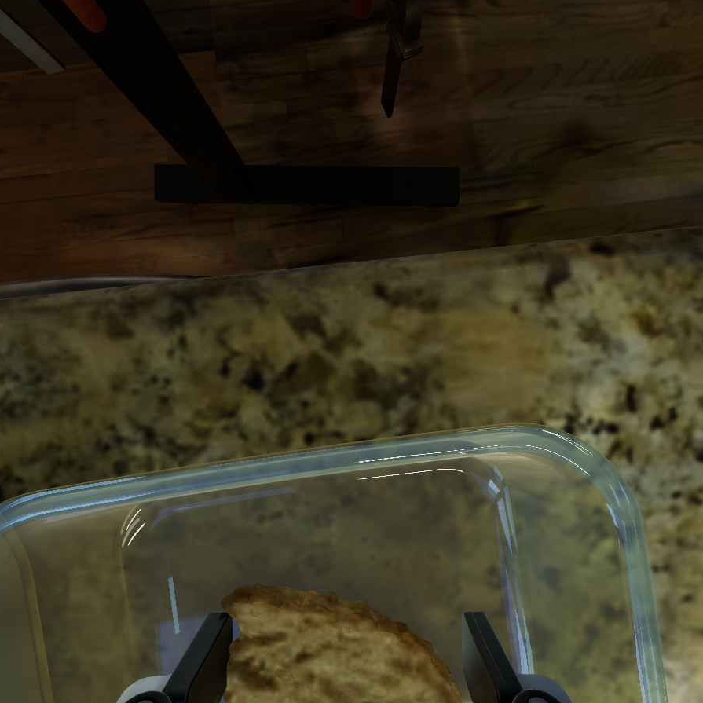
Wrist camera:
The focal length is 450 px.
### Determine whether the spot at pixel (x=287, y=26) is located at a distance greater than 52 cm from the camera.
yes

